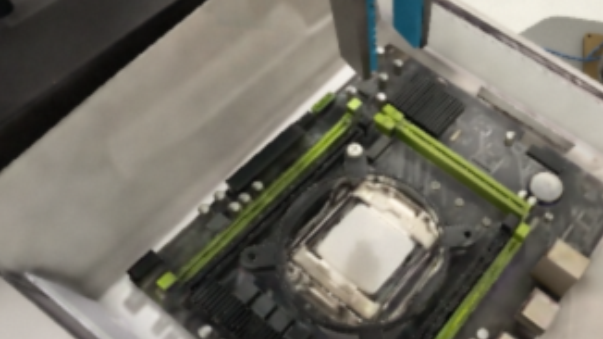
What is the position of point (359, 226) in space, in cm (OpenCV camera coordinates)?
(3.3, 3.1, 29.2)

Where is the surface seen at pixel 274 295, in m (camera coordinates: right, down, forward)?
(-0.011, 0.065, 0.290)

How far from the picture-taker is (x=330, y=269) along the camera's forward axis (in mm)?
282

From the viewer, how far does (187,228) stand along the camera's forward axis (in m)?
0.32

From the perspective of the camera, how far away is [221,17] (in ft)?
0.95

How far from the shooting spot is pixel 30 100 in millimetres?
259

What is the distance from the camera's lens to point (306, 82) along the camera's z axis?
1.165 feet

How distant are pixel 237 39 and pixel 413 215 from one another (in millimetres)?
130

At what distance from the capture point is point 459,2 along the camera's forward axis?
32.2 centimetres

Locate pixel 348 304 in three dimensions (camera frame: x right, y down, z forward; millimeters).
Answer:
(25, 68, 273)

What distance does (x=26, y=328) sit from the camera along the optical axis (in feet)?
0.81

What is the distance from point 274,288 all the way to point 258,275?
0.01 meters

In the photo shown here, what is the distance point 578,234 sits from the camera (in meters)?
0.28

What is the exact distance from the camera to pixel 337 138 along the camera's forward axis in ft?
1.07
